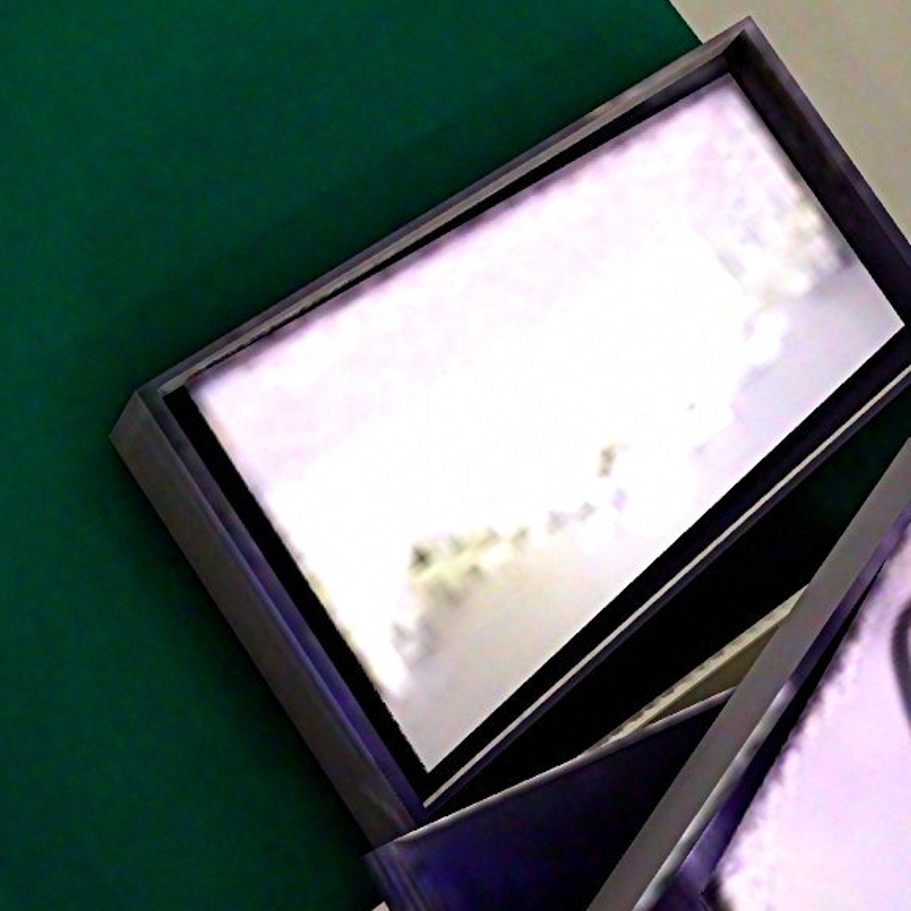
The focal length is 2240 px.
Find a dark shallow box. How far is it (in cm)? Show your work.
Location: (567, 826)
Endpoints: (548, 770), (601, 888)
Size in pixels = sqrt((601 - 548)^2 + (888 - 770)^2) = 129 px
Real size ≈ 2.4 cm
Distance = focal length * real size / size in pixels = 2240 * 2.4 / 129 = 41.7 cm
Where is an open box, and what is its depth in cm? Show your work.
Location: (419, 520)
Endpoints: (426, 212), (673, 595)
Size in pixels = sqrt((673 - 426)^2 + (595 - 212)^2) = 456 px
Real size ≈ 9.8 cm
Distance = focal length * real size / size in pixels = 2240 * 9.8 / 456 = 48.1 cm
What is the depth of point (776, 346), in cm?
50.5
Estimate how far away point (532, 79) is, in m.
0.533
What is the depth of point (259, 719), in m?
0.464
